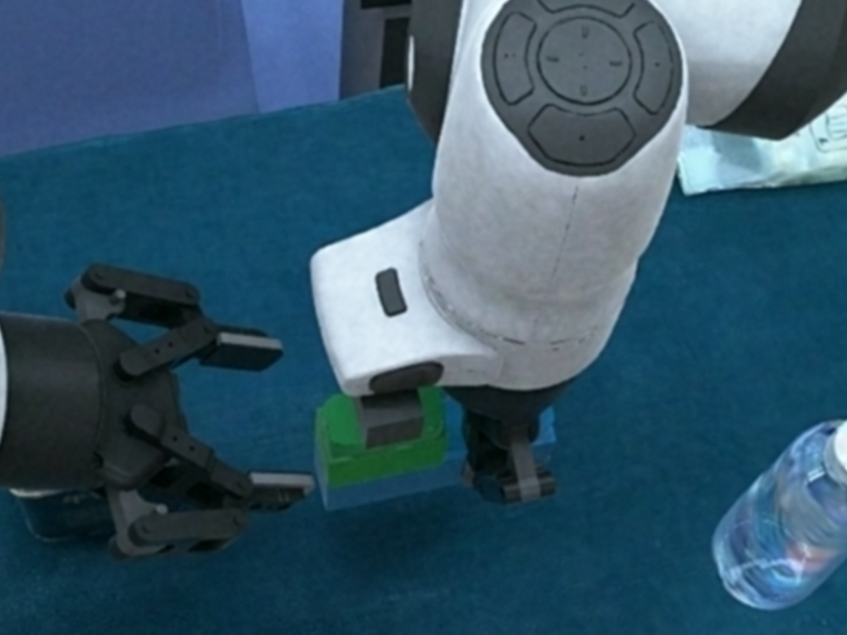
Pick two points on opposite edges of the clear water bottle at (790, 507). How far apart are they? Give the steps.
True size ≈ 6.1 cm
Edges: (759, 477), (845, 560)
Size in pixels = √((845 − 759)² + (560 − 477)²) = 120 px
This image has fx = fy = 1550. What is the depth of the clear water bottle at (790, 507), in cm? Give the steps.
Depth = focal length × true size / size in pixels = 1550 × 6.1 / 120 = 78.8 cm
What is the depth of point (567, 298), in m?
0.59
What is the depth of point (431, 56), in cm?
58.4
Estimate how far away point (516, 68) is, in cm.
51.9
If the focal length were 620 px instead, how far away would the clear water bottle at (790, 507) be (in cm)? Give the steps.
Depth = focal length × true size / size in pixels = 620 × 6.1 / 120 = 31.5 cm
